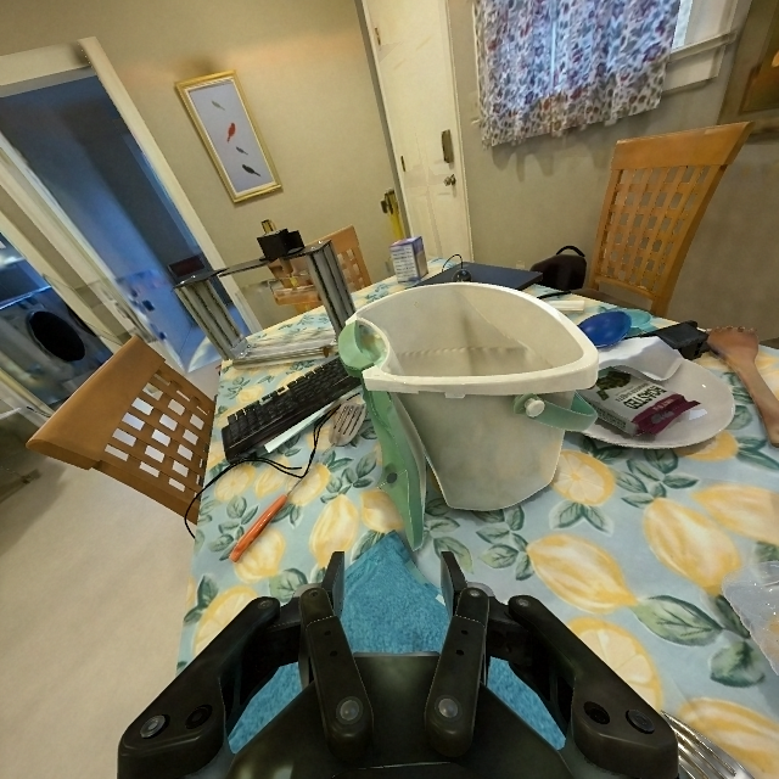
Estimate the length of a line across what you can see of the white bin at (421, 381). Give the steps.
Actual size ≈ 31.1 cm
Opposite edges: (425, 286), (523, 500)
Size in pixels = √((523 − 425)² + (500 − 286)²) = 235 px
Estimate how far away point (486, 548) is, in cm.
35.3
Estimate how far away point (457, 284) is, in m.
0.443
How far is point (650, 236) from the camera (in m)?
1.066
